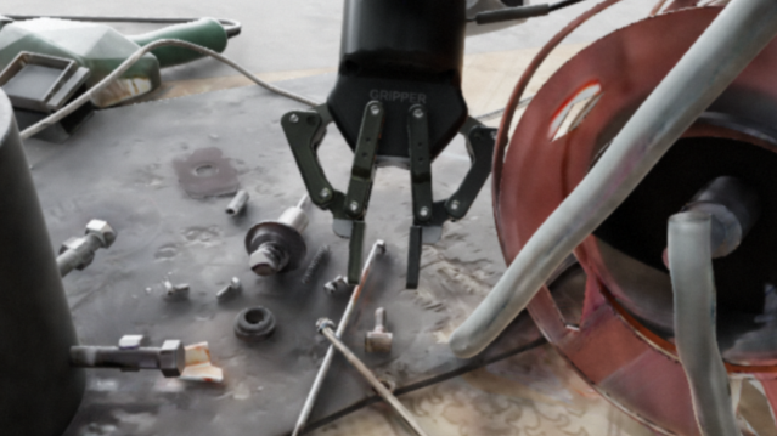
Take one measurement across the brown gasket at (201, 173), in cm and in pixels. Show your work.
Physical size ≈ 4.7 cm
Opposite edges: (177, 179), (236, 166)
Size in the image = √((236 − 177)² + (179 − 166)²) = 60 px
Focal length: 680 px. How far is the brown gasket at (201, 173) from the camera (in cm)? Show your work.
Distance from the camera = focal length × physical size / size in the image = 680 × 4.7 / 60 = 53.3 cm
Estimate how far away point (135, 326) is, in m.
0.408
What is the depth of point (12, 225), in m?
0.274
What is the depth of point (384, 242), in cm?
49.7
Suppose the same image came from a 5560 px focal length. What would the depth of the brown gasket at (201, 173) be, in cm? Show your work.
Distance from the camera = focal length × physical size / size in the image = 5560 × 4.7 / 60 = 435.5 cm
